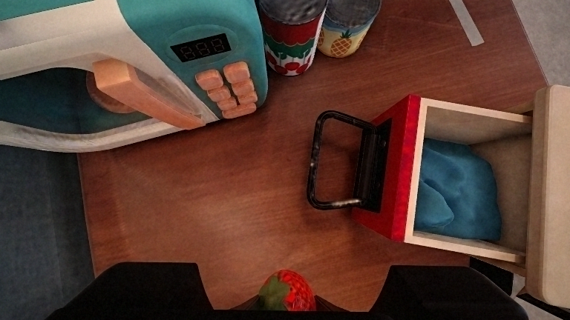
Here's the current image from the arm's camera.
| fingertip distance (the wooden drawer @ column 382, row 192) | 11.1 centimeters |
